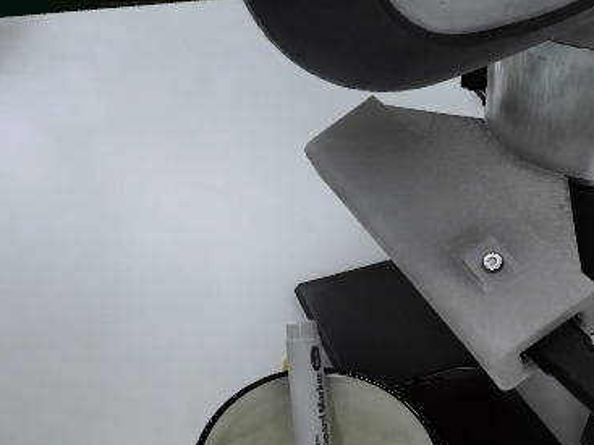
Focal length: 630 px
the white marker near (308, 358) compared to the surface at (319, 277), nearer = the white marker near (308, 358)
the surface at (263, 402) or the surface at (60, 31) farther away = the surface at (60, 31)
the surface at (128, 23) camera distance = 830 millimeters
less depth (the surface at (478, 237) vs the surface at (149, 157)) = the surface at (478, 237)
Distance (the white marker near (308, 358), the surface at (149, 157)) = 368 millimeters
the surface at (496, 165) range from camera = 229 millimeters
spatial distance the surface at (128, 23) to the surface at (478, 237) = 733 millimeters
